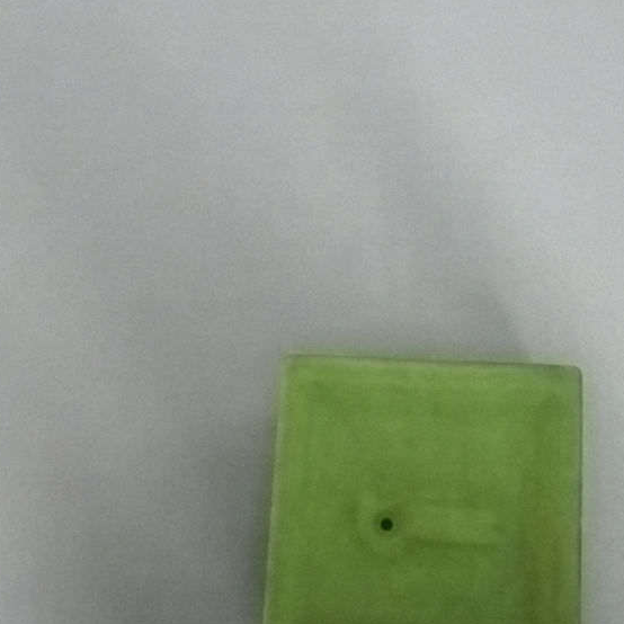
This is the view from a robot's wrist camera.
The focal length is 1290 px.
Input: Which sits further from the lens, point (x=579, y=232) or the yellow green block seen at (x=488, y=484)?
Output: point (x=579, y=232)
Input: What's the distance from my viewpoint to point (x=479, y=5), in cm?
Output: 30.4
Input: How far off is point (x=479, y=5) from the yellow green block seen at (x=488, y=484), in cm?
Output: 12.8
Input: Find the depth of point (x=156, y=196). I need it in cm.
Output: 30.1
Input: what depth is point (x=117, y=9) at
I need it in cm.
Output: 31.2
Input: How far into the scene is point (x=277, y=250), counting from the camera, in cm?
Output: 29.5
Input: How far is point (x=409, y=206) from where the picture was taken, in cm?
Output: 29.5
